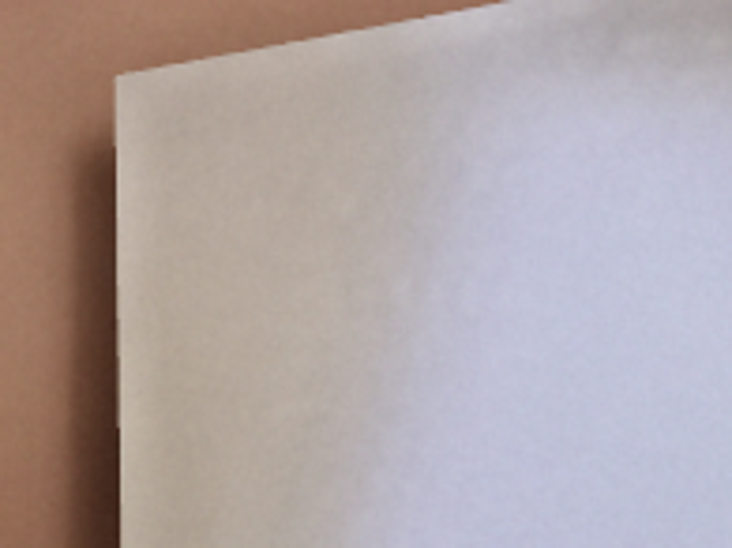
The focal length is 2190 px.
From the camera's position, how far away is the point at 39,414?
139 millimetres

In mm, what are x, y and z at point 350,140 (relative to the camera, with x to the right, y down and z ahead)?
(-1, -8, 125)

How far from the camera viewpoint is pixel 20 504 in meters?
0.137

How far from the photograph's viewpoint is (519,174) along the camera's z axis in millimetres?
123

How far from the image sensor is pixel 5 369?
0.458 feet

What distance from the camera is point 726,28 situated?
0.409 ft

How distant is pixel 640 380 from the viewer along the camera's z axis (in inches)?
4.68

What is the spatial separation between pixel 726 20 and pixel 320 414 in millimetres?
32

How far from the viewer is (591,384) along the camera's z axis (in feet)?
0.391

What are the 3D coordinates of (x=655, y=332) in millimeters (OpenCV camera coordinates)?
(16, 3, 120)

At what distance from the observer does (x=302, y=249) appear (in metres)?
0.124

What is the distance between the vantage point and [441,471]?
0.119 meters

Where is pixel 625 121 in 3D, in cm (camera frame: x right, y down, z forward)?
(1.5, -0.9, 12.4)

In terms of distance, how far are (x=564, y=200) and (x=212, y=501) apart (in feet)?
0.084
